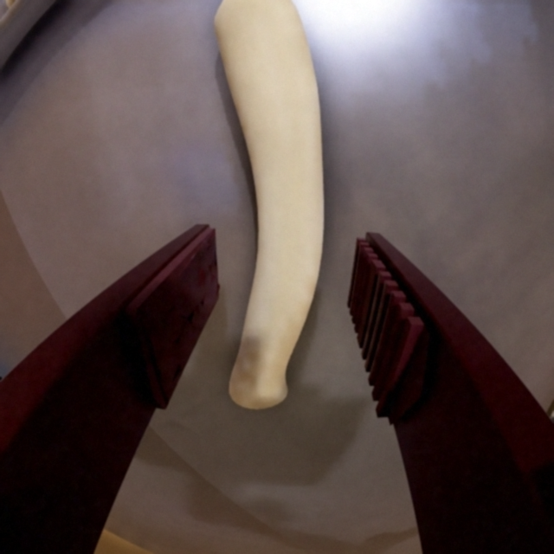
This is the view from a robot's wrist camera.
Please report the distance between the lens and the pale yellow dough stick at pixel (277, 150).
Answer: 8.6 centimeters.
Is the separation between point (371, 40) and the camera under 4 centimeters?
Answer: No.
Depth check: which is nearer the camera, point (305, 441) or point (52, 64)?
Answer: Point (52, 64).
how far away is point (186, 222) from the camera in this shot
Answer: 12.3 centimeters.
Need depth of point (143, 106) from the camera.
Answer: 10.0 centimeters.
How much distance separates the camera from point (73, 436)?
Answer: 2.2 centimeters.
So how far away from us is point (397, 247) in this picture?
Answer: 12.2 centimeters.
